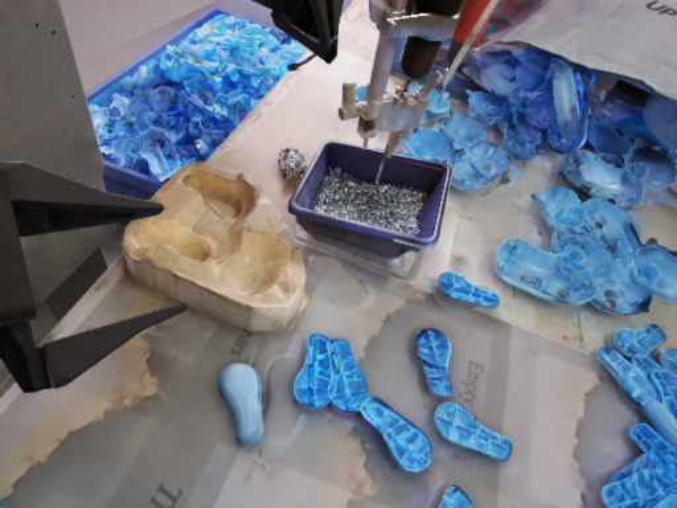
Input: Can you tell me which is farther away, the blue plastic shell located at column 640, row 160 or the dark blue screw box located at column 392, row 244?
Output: blue plastic shell
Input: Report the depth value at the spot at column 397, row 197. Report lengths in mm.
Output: 555
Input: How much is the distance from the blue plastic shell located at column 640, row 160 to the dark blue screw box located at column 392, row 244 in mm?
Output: 480
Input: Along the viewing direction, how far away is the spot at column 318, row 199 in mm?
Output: 554
